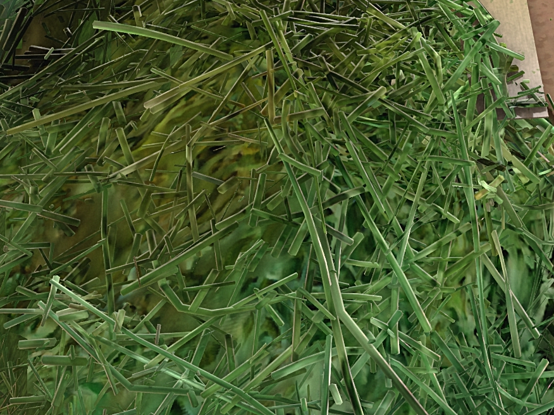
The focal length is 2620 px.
If I'm looking through this camera, how far away is the surface at (509, 110) (metres)? Roughly is fine.
2.5 meters
If I'm looking through this camera, how far away is the surface at (482, 394) (metres)? Roughly is fine.
2.5 meters
If I'm looking through this camera, how far away is the surface at (245, 404) (metres)? Roughly is fine.
2.4 meters
If I'm looking through this camera, how far away is the surface at (313, 389) (metres)? Roughly is fine.
2.5 meters
